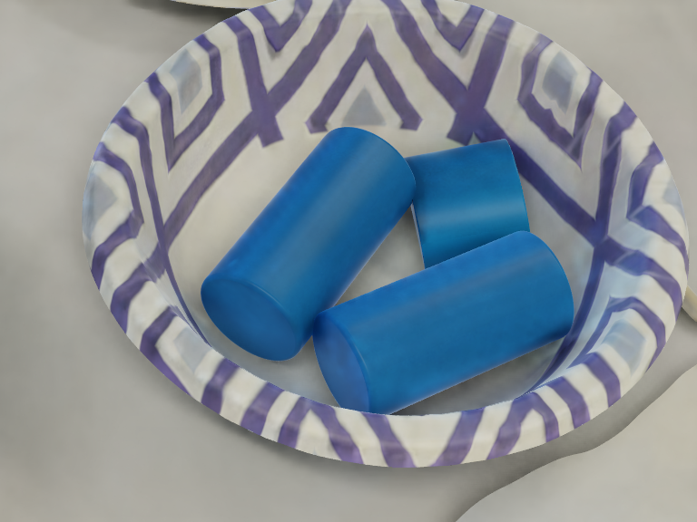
[INFO] the blue cylinder located at column 250, row 289 depth (from camera): 38.6cm
[INFO] depth to the point at column 468, row 159: 43.0cm
[INFO] the blue cylinder located at column 250, row 289 → the point at column 468, row 159 length: 7.9cm
[INFO] distance camera to the point at column 329, row 106: 44.9cm
[INFO] depth at the point at column 568, row 80: 43.0cm
[INFO] the point at column 551, row 363 ↔ the point at column 154, row 123 distance: 11.8cm
[INFO] sensor-to-point at column 154, row 123 distance: 41.0cm
[INFO] nearer to lens (the point at column 202, row 199 / the point at column 289, row 442): the point at column 289, row 442
